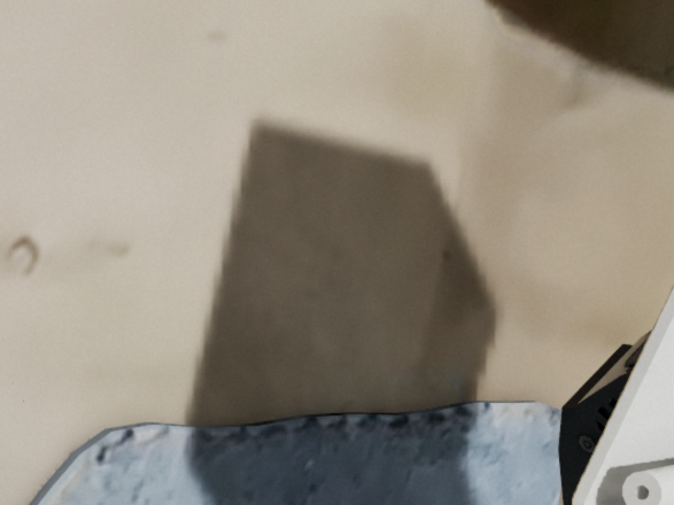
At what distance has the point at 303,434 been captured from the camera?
46.9 centimetres

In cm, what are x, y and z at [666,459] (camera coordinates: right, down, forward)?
(6.5, 4.1, 34.5)

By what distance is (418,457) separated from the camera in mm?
509

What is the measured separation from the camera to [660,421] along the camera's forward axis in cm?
32.9

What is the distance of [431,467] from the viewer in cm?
51.5

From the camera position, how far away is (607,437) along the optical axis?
311 millimetres

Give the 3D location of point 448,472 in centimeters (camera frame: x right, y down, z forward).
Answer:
(3.3, 6.5, 52.2)

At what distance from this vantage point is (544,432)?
557 millimetres

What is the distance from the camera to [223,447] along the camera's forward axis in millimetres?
447

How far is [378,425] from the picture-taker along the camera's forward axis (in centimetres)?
49.2

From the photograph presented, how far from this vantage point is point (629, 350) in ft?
1.271
